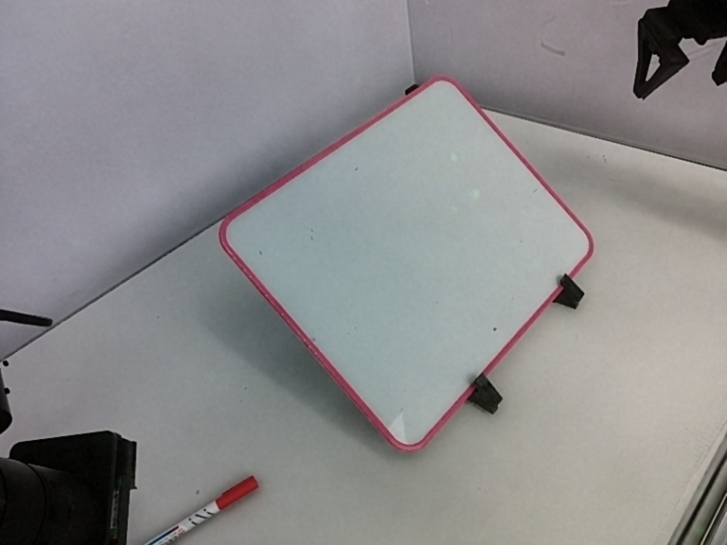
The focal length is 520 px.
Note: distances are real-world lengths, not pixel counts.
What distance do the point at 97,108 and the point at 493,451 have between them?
63.5cm

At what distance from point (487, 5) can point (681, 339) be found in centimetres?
63.7

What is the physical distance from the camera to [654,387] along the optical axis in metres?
0.507

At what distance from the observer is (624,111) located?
828 millimetres

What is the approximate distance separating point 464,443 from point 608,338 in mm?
199

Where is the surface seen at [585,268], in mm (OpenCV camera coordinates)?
(272, -5, 635)

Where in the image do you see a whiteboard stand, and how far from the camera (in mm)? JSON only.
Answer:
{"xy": [489, 396], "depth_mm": 499}

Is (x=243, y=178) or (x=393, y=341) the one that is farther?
(x=243, y=178)

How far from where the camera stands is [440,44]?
99.9 cm

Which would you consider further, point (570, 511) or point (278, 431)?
point (278, 431)

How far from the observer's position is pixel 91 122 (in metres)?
0.678

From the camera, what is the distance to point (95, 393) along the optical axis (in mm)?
623

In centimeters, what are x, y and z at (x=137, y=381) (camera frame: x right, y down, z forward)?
(-27.2, 13.2, 62.5)

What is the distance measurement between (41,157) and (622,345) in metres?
0.722

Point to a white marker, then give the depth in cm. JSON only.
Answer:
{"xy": [182, 527], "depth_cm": 47.5}

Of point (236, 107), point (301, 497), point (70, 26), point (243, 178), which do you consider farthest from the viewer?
point (243, 178)

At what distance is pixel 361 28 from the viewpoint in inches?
36.92

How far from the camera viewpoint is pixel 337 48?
91.7cm

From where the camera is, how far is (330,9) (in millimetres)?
874
